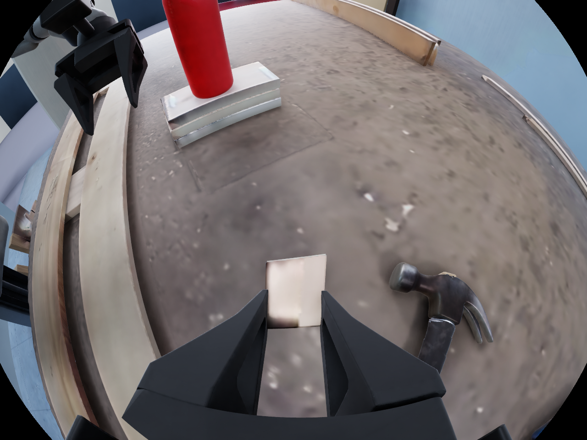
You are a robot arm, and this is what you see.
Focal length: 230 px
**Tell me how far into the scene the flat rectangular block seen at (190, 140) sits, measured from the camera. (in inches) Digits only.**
10.0

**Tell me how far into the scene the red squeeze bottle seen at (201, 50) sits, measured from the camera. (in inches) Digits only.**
6.8

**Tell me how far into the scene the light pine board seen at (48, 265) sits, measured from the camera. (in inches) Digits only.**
6.1

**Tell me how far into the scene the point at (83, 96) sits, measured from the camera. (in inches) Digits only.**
5.8

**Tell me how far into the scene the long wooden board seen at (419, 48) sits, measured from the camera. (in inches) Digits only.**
14.5

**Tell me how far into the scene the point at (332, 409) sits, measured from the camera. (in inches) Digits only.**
2.7

